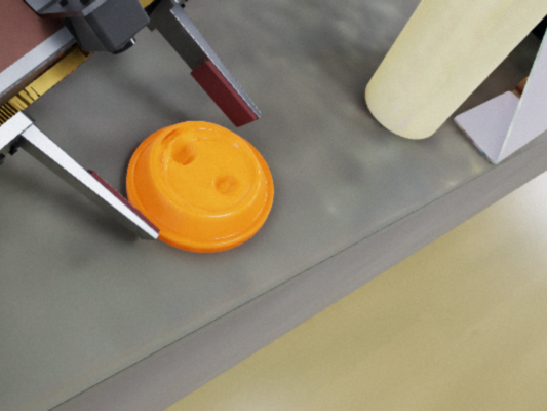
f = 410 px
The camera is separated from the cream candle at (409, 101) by 309 millimeters.
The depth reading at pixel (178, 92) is 291 millimeters.
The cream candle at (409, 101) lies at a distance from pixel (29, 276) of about 275 millimeters.
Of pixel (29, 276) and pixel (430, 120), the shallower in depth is pixel (29, 276).
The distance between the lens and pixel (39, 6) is 166 millimeters.
